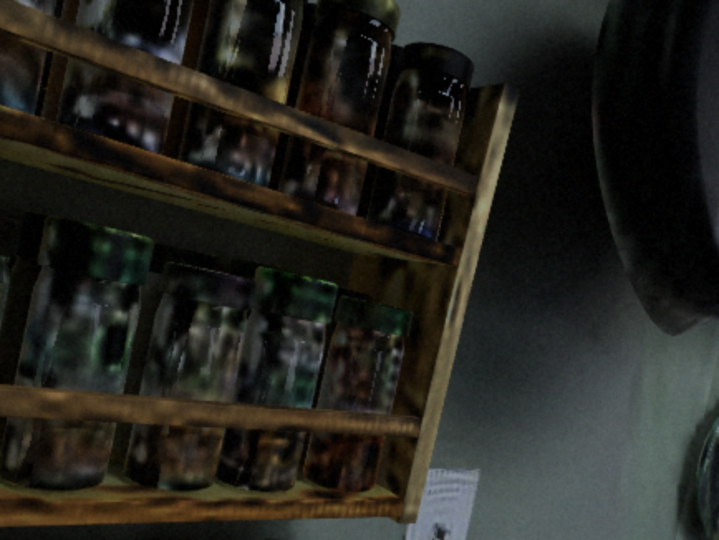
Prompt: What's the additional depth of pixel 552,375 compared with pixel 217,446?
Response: roughly 11.0 inches

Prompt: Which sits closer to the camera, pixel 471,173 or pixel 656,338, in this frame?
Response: pixel 471,173

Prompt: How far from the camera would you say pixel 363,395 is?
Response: roughly 14.0 inches

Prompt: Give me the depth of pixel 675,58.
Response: roughly 15.4 inches

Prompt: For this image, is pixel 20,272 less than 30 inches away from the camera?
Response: yes

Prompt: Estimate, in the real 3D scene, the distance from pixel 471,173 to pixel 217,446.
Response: roughly 7.5 inches

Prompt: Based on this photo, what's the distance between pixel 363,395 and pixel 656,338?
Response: roughly 17.9 inches

